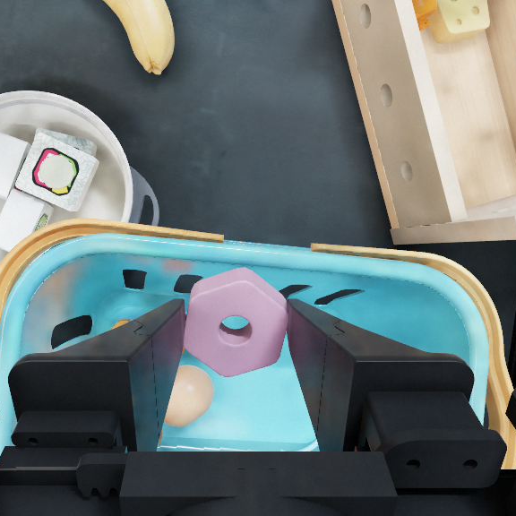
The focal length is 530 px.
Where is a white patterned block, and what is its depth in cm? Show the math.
Location: (57, 167)
Opposite edges: (45, 200), (69, 145)
Span in pixels = sqrt((69 - 45)**2 + (200 - 145)**2) = 60 px
Physical span ~ 3.6 cm
Distance = focal length * physical span / span in pixels = 530 * 3.6 / 60 = 31.8 cm
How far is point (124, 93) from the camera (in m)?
0.371
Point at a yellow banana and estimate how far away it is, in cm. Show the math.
Location: (152, 55)
Opposite edges: (129, 38), (170, 15)
Span in pixels = sqrt((170 - 129)**2 + (38 - 15)**2) = 47 px
Physical span ~ 3.2 cm
Distance = focal length * physical span / span in pixels = 530 * 3.2 / 47 = 36.1 cm
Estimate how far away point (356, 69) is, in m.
0.382
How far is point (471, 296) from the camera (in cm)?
28.1
